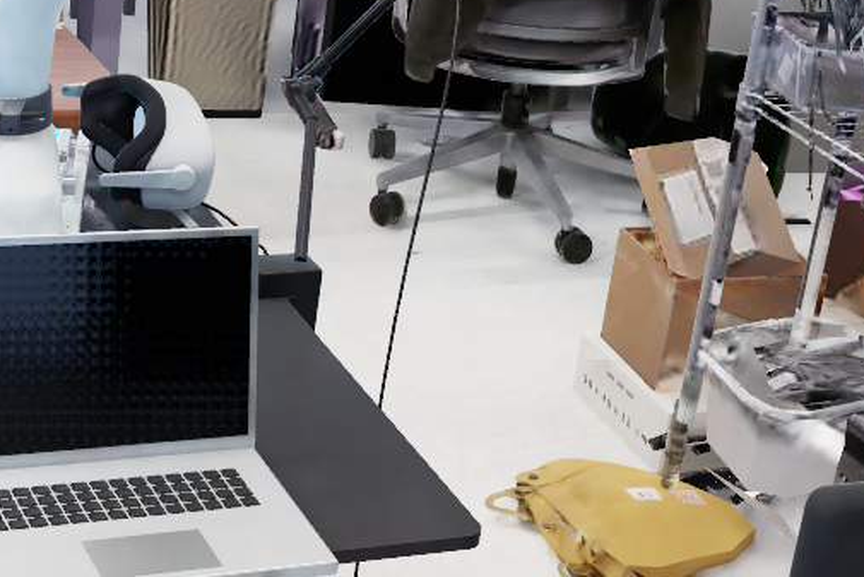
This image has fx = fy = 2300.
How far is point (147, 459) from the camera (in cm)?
209.5
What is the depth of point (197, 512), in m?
2.021
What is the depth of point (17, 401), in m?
2.034
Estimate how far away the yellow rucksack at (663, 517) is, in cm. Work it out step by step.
Real size ≈ 36.6 cm
Edges: (520, 517), (743, 517)
Size in the image = 743 - 520 = 223 px
Depth = focal length · real size / size in the image = 2300 · 36.6 / 223 = 377.5 cm
